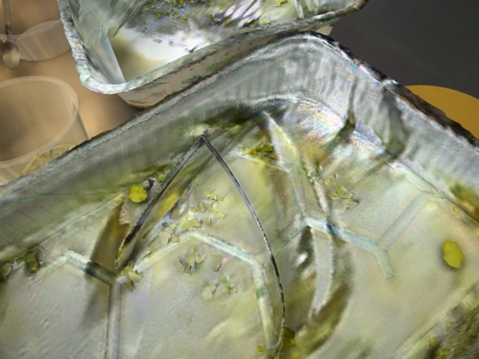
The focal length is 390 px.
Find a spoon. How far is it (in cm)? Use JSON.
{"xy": [10, 47], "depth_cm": 47.2}
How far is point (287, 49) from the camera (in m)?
0.400
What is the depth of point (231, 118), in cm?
39.8
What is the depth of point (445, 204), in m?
0.335
